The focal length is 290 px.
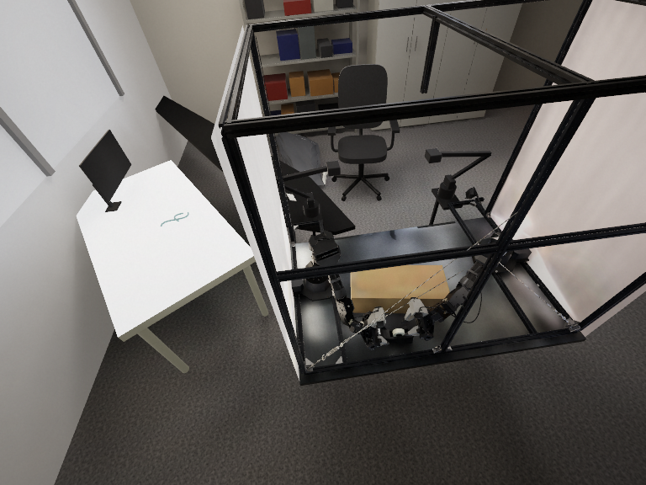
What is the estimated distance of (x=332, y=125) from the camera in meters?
0.455

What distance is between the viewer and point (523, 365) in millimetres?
1861

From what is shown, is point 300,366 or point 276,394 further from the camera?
point 276,394

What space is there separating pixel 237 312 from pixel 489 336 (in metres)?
1.702

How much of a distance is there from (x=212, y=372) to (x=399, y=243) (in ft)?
4.870

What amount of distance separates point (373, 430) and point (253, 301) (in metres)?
1.220

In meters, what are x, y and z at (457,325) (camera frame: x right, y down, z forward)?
(0.472, 0.291, 1.028)

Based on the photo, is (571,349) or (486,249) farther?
(571,349)

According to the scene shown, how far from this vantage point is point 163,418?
1.784 meters

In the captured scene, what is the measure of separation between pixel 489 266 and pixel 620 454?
1699 millimetres

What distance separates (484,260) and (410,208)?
72.46 inches

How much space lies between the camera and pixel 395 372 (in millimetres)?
1882

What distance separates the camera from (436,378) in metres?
1.842

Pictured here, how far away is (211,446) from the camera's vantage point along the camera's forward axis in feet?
5.481

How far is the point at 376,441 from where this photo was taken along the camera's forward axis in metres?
1.638

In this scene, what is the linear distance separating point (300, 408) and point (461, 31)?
1.923 metres

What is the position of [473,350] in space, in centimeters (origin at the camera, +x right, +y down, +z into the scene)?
(62.4, 44.9, 121.6)

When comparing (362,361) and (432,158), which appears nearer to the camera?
(362,361)

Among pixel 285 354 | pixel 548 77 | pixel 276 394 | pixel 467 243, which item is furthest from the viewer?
pixel 285 354

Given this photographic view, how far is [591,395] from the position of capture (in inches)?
67.93

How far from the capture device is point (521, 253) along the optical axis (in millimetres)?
1456

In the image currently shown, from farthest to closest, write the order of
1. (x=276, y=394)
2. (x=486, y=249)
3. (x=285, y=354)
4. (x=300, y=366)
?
(x=285, y=354)
(x=276, y=394)
(x=300, y=366)
(x=486, y=249)

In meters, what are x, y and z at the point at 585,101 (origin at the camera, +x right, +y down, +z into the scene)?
(0.424, -0.227, 0.472)
